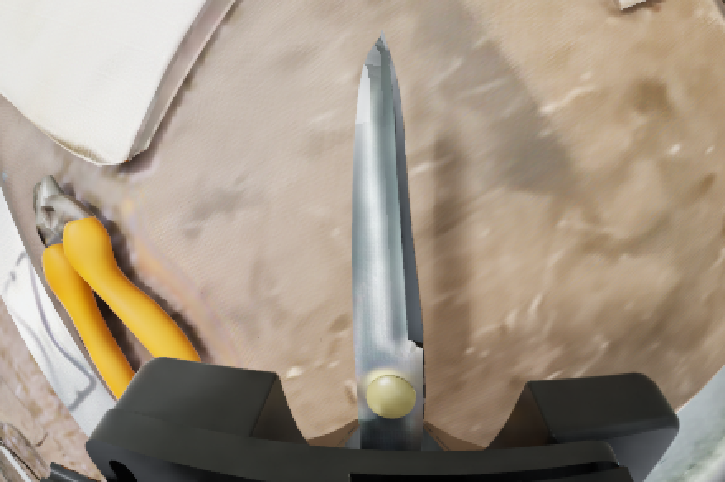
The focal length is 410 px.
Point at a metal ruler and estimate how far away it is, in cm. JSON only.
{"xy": [0, 238], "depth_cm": 16.2}
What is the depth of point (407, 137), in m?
0.182
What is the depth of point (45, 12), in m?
0.138
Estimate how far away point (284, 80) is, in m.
0.175
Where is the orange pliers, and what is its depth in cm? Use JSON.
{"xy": [86, 268], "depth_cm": 15.4}
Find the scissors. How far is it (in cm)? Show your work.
Pixel: (377, 195)
Endpoints: (352, 242), (412, 239)
Size in the image = √((412 - 352)² + (242 - 239)²) = 60 px
True size ≈ 1.9 cm
Distance from the camera = focal length · true size / size in the image = 410 · 1.9 / 60 = 13.0 cm
